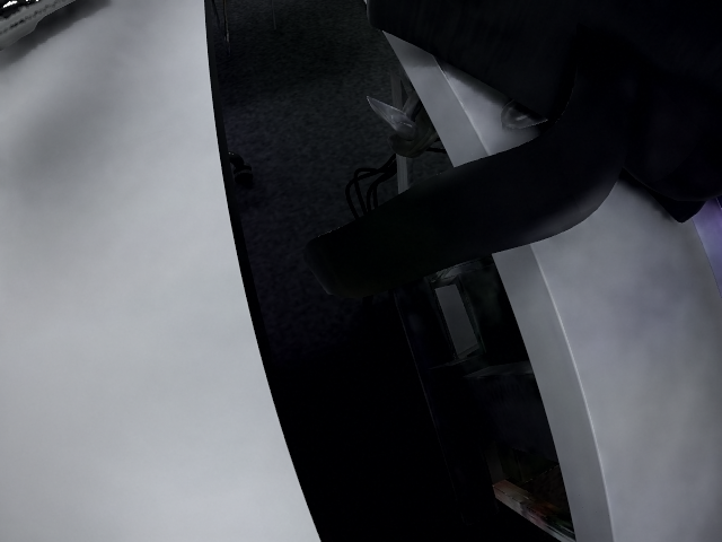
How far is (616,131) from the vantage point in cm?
6.0

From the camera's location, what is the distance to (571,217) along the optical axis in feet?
0.23

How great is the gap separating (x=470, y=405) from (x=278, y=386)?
17.97 inches

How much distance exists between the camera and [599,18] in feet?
0.18

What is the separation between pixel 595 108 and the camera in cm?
6.1

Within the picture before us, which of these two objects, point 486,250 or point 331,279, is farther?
point 331,279

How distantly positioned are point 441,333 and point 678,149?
69.6 cm

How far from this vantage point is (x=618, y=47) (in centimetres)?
5.8

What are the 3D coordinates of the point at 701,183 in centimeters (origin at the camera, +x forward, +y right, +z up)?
(6.4, 8.5, 2.2)

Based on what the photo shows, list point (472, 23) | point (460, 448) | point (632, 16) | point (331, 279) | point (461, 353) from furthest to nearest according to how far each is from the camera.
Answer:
point (460, 448) → point (461, 353) → point (331, 279) → point (472, 23) → point (632, 16)

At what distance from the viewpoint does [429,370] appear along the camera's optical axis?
68.3 centimetres

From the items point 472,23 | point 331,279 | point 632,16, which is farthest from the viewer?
point 331,279

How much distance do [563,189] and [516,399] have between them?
13.33 inches

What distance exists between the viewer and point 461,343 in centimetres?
50.3

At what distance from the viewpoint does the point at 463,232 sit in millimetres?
91

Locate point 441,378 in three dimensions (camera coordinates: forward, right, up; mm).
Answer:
(609, 137, -183)

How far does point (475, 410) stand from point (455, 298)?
0.16m

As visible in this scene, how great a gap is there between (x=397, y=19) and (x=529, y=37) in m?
0.04

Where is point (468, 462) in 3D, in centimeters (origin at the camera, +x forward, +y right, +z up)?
(66.1, 21.5, -38.1)

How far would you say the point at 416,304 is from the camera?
750mm

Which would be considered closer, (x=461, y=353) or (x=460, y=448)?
(x=461, y=353)

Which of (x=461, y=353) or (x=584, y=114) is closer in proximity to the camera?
(x=584, y=114)

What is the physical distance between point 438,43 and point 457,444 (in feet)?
2.39
